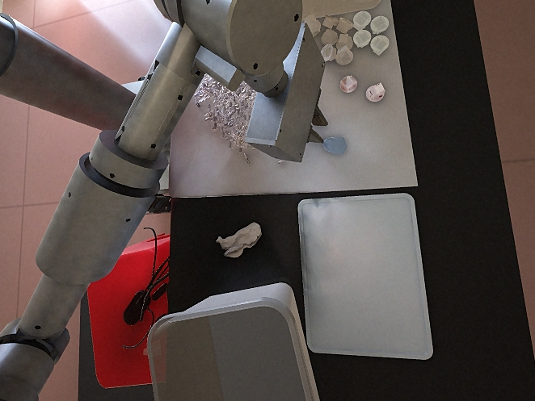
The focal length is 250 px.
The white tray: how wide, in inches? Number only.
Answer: 7.5
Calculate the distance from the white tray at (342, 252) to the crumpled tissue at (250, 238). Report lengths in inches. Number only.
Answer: 6.3
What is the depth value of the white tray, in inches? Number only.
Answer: 16.7
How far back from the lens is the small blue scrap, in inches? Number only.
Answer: 17.2
